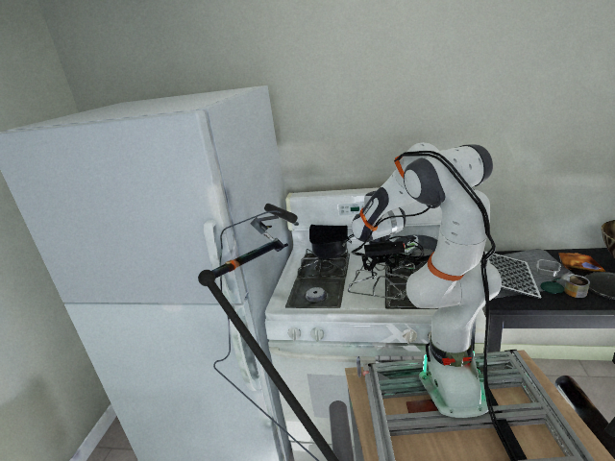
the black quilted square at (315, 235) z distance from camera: 1.76 m.
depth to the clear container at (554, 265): 1.82 m.
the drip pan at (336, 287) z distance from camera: 1.65 m.
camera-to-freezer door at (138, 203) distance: 1.26 m.
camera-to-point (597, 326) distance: 1.59 m.
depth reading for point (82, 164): 1.23 m.
